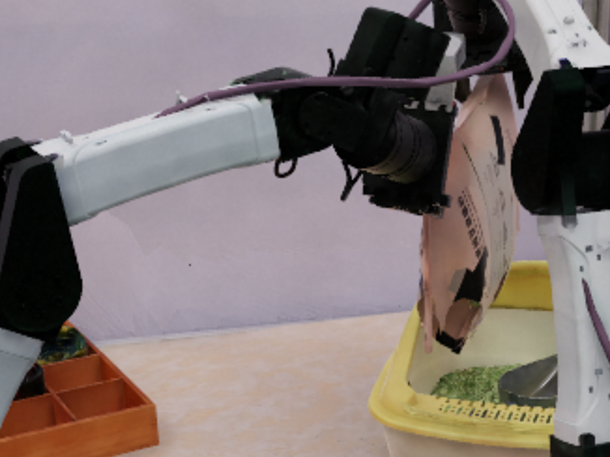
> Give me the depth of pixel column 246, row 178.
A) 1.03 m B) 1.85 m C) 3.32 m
B) 1.85 m
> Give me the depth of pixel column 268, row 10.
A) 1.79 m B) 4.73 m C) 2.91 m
A) 1.79 m
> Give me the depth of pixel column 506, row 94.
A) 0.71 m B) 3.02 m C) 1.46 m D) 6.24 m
C) 1.46 m
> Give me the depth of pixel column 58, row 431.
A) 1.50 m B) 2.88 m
A) 1.50 m
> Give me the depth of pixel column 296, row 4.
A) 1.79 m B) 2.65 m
A) 1.79 m
